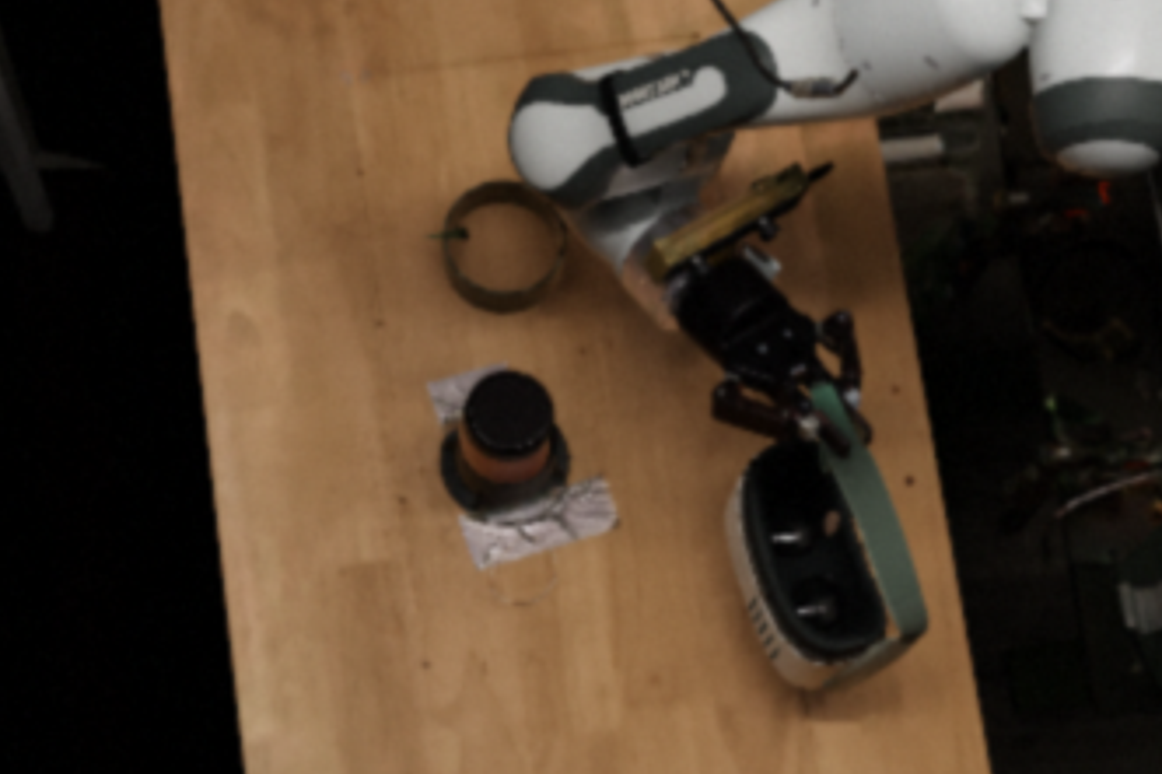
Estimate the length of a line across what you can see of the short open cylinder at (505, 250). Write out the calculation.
Actual size ≈ 10.9 cm
Edges: (452, 209), (552, 287)
Size in the image = √((552 - 452)² + (287 - 209)²) = 127 px
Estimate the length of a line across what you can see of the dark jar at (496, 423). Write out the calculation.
Actual size ≈ 6.8 cm
Edges: (462, 417), (549, 434)
Size in the image = √((549 - 462)² + (434 - 417)²) = 89 px
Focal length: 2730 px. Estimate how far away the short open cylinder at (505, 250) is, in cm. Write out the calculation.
Distance from the camera = focal length × actual size / size in the image = 2730 × 10.9 / 127 = 234.3 cm
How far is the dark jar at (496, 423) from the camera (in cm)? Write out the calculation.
Distance from the camera = focal length × actual size / size in the image = 2730 × 6.8 / 89 = 208.6 cm
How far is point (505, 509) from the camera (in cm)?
223.2
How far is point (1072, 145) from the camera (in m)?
1.782
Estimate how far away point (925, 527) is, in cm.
228.4
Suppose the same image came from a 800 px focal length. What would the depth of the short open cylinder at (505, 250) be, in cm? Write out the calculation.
Distance from the camera = focal length × actual size / size in the image = 800 × 10.9 / 127 = 68.7 cm
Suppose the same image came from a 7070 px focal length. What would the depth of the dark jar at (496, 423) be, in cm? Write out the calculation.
Distance from the camera = focal length × actual size / size in the image = 7070 × 6.8 / 89 = 540.2 cm
